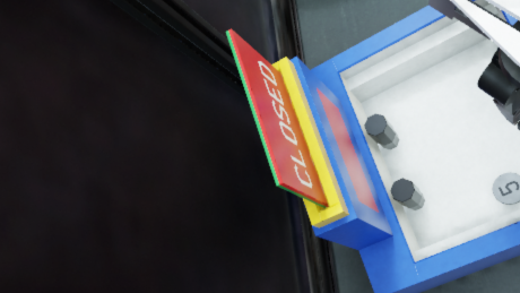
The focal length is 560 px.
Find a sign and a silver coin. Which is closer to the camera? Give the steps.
Sign: pixel (266, 77), depth ≈ 34.4 cm
Silver coin: pixel (509, 184), depth ≈ 44.9 cm
Compare the depths: 34.4 < 44.9
Closer: sign
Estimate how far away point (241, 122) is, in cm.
46.2
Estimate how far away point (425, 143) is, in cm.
48.7
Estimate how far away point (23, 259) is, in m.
0.236
